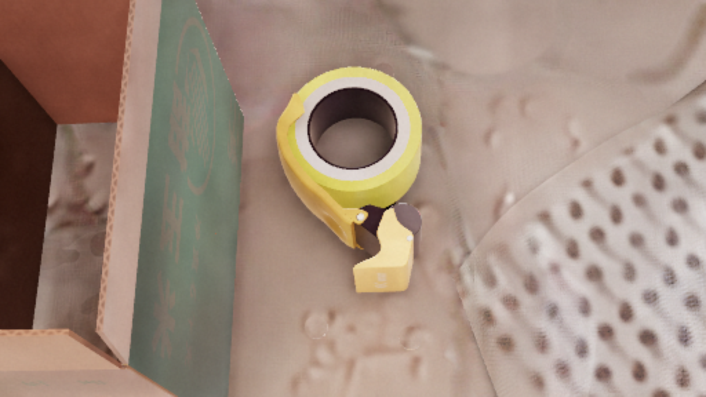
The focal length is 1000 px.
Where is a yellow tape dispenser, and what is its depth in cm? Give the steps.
Pixel: (372, 226)
Edge pixels: (349, 67), (349, 246)
Size in the image = 246 - 67 = 179 px
Real size ≈ 14.2 cm
Depth = focal length · real size / size in the image = 1000 · 14.2 / 179 = 79.3 cm
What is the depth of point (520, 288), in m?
0.771
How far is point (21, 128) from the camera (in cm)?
76.1
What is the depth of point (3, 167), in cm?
72.8
